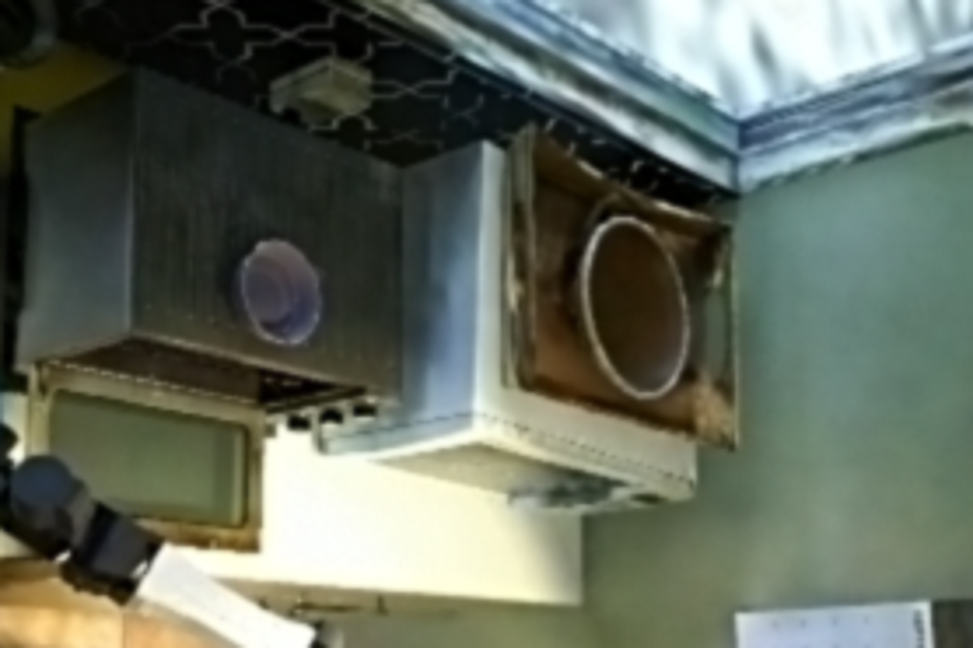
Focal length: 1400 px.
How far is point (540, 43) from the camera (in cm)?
191.3
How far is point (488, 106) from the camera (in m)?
1.938
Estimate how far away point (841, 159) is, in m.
2.157
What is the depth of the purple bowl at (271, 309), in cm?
157.3
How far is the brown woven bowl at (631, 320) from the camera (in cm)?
193.0
